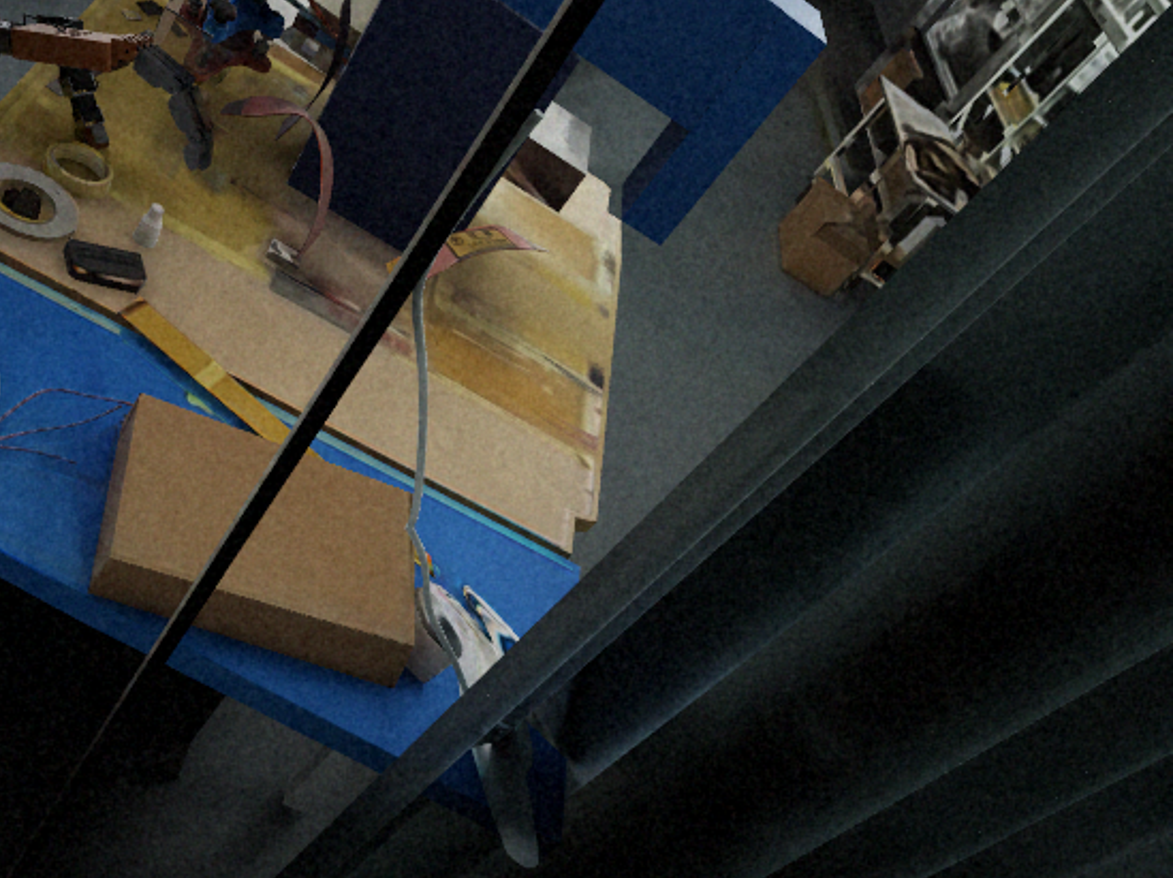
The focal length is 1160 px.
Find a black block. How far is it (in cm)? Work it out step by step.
Position in the image: (112, 265)
Edges: (64, 257), (147, 275)
Span in pixels = √((147 − 64)² + (275 − 257)²) = 85 px
Physical span ≈ 10.6 cm
Distance = focal length × physical span / span in pixels = 1160 × 10.6 / 85 = 144.7 cm
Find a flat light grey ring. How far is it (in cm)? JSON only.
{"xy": [60, 206], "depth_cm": 155.2}
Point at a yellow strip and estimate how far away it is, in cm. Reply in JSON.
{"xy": [193, 364], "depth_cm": 152.7}
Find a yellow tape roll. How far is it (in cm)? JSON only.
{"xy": [73, 186], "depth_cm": 157.9}
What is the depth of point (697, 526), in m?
1.010
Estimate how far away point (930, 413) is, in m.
1.077
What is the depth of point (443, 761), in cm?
130.6
